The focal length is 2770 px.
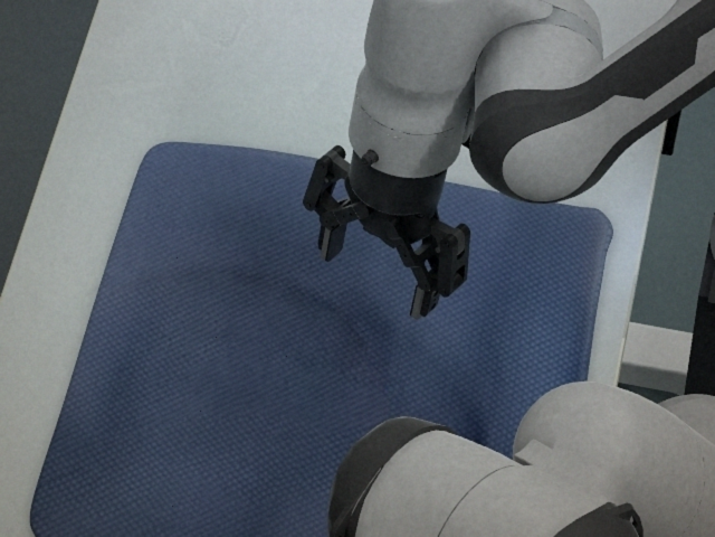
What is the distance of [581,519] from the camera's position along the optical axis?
1.681 m

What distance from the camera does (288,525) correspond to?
91.21 inches

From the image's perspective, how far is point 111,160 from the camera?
2529 mm

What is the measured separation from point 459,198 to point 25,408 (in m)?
0.433

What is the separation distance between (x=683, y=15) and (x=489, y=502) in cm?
42.7

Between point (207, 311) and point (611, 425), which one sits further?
point (207, 311)

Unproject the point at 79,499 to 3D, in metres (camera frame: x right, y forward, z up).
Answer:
(-0.234, 2.335, -0.195)

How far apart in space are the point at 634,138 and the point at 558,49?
0.292 feet

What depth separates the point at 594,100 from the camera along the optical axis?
1.960 meters

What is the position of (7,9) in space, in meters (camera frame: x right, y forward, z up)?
(-0.456, 3.602, 0.336)

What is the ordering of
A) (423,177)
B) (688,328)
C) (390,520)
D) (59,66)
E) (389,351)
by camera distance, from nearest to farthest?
1. (390,520)
2. (423,177)
3. (389,351)
4. (688,328)
5. (59,66)

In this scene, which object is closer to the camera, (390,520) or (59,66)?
(390,520)

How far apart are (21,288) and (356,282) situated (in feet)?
0.978

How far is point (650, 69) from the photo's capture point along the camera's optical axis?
6.386 ft

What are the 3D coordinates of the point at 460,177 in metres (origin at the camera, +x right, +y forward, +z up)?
(0.094, 2.509, 0.083)

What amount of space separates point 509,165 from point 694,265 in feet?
4.626

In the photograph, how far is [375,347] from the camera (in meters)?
2.408

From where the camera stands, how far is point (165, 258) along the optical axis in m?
2.463

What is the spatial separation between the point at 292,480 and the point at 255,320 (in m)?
0.163

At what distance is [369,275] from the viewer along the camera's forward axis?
2.447 m

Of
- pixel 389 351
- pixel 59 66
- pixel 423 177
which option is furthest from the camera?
pixel 59 66

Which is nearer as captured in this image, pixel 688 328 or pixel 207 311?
pixel 207 311

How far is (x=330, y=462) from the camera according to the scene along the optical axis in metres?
2.348
